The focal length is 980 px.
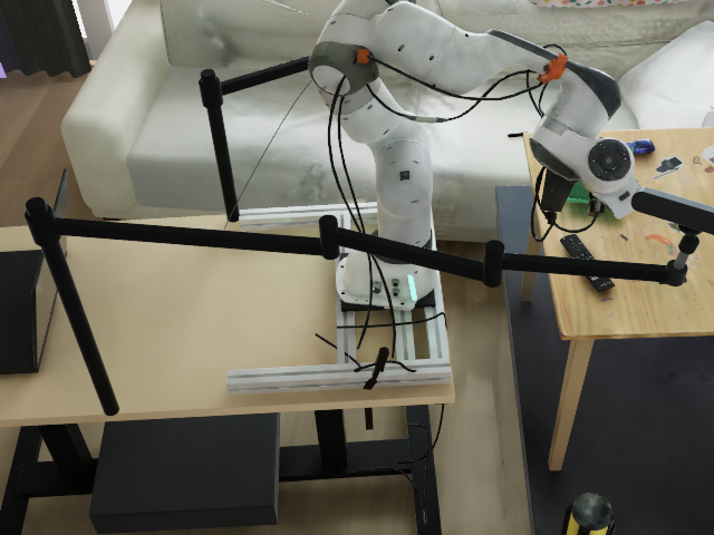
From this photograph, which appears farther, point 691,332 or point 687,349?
point 687,349

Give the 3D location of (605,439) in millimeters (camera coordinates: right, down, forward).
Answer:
(570, 396, 2260)

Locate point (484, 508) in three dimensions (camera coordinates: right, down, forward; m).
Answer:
(0.342, 0.647, 2.633)

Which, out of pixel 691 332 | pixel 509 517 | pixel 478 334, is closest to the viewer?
pixel 691 332

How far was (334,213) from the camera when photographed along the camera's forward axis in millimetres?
2335

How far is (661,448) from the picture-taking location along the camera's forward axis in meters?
2.237

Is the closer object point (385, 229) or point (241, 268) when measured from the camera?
point (385, 229)

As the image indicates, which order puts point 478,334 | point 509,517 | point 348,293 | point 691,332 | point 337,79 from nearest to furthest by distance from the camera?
point 337,79 < point 691,332 < point 348,293 < point 509,517 < point 478,334

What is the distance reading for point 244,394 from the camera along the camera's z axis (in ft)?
6.634

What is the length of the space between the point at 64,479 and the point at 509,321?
1266mm

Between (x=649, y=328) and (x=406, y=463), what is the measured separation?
0.962m

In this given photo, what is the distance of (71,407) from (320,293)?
58.5 centimetres

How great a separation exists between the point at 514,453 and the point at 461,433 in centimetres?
16.1

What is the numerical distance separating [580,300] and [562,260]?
1.527 ft

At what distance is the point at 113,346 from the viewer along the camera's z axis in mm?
2132

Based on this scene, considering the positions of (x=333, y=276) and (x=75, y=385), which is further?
(x=333, y=276)

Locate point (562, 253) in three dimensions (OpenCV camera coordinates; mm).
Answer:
(412, -28, 1968)

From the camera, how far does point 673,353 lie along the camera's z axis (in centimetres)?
242.7

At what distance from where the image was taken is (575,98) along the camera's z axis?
1.632m

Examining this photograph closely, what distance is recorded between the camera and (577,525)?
4.967 ft

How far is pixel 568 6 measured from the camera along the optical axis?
3.255 meters

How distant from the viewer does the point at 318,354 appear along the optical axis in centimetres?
208.9

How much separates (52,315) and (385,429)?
1050mm
